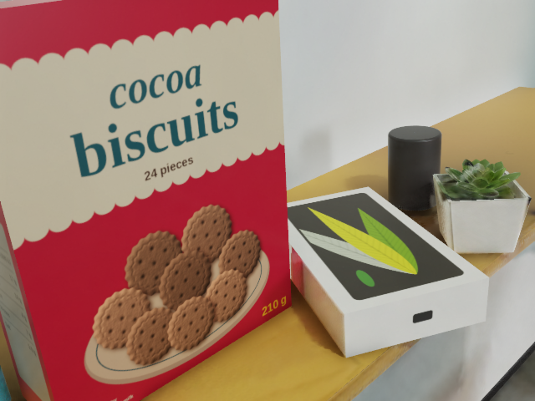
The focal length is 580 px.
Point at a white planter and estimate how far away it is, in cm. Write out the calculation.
Position in the image: (470, 220)
Opposite edges: (436, 207), (529, 204)
Apparent size = √((529 − 436)² + (207 − 204)²) = 93 px
Real size ≈ 6.4 cm
Depth = focal length × real size / apparent size = 580 × 6.4 / 93 = 39.9 cm
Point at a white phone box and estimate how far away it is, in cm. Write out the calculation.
Position in the image: (374, 275)
Opposite edges: (296, 285), (447, 246)
Apparent size = √((447 − 296)² + (285 − 246)²) = 156 px
Real size ≈ 9.5 cm
Depth = focal length × real size / apparent size = 580 × 9.5 / 156 = 35.3 cm
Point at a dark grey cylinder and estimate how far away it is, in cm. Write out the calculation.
Position in the image: (417, 174)
Opposite edges: (415, 125), (415, 210)
Apparent size = 210 − 125 = 85 px
Real size ≈ 7.0 cm
Depth = focal length × real size / apparent size = 580 × 7.0 / 85 = 47.8 cm
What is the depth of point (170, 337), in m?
0.292
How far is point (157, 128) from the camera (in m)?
0.254
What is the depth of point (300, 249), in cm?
36.2
